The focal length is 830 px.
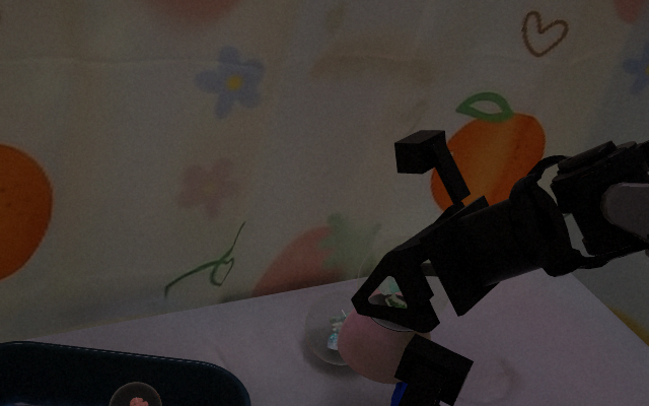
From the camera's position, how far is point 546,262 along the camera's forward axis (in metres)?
0.597

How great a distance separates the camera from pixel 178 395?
0.771 m

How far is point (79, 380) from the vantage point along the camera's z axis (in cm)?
75.5

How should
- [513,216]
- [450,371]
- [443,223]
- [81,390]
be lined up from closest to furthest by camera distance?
[450,371]
[513,216]
[443,223]
[81,390]

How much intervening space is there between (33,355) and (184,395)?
0.453ft

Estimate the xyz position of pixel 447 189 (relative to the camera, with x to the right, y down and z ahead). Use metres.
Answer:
(0.094, -0.010, 0.640)

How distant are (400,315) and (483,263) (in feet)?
0.255

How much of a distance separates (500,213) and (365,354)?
176 millimetres

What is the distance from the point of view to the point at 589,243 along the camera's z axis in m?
0.571

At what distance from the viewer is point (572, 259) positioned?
610 millimetres

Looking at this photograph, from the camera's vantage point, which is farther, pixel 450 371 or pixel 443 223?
pixel 443 223

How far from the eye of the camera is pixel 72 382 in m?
0.755

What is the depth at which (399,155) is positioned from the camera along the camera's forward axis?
0.643m

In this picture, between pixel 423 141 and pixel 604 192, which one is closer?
pixel 604 192

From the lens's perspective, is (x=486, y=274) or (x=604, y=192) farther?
(x=486, y=274)

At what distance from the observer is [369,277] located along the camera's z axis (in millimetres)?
660

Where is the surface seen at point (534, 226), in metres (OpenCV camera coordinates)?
(0.151, 0.017, 0.601)

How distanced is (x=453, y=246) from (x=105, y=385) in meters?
0.348

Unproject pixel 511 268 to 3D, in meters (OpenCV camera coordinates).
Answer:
(0.138, 0.048, 0.615)

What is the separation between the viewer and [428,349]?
54.3 centimetres

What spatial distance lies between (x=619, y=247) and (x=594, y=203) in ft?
0.108

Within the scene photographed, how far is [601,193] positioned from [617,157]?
0.025 metres

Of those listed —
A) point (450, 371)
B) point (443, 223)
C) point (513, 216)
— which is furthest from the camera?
point (443, 223)
